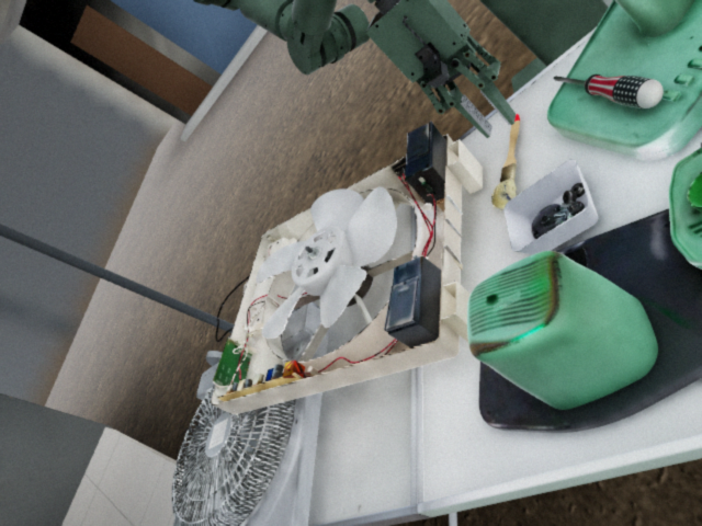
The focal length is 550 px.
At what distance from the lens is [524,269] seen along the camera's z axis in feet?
1.594

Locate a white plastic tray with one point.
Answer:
[548, 185]

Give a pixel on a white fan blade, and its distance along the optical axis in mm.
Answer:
(342,275), 768 mm

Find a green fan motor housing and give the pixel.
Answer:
(551, 347)

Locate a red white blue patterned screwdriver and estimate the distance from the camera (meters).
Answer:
(652, 90), 0.586 meters

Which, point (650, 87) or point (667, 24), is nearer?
point (650, 87)

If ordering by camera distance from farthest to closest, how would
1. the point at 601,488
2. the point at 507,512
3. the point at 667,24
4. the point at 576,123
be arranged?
the point at 507,512, the point at 601,488, the point at 576,123, the point at 667,24

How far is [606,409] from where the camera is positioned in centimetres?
51.5

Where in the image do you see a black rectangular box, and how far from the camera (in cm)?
[423, 149], 81.6 cm

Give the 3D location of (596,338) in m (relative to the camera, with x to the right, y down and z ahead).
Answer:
(0.203, 0.062, 0.454)

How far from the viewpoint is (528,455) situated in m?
0.576

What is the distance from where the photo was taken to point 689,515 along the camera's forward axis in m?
1.044

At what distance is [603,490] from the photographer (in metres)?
1.190

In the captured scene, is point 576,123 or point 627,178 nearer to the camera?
point 627,178

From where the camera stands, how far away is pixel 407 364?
2.272ft

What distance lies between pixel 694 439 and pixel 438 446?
30.1 cm

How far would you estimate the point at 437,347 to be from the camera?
25.57 inches

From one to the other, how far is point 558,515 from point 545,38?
1.027 meters

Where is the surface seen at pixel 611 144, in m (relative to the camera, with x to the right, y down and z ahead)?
(0.308, -0.141, 0.647)

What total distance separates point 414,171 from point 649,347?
41.4cm

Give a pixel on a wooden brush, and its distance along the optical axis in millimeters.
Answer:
(507, 174), 787 millimeters

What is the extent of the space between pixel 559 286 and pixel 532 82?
520 mm

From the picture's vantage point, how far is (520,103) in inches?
33.98
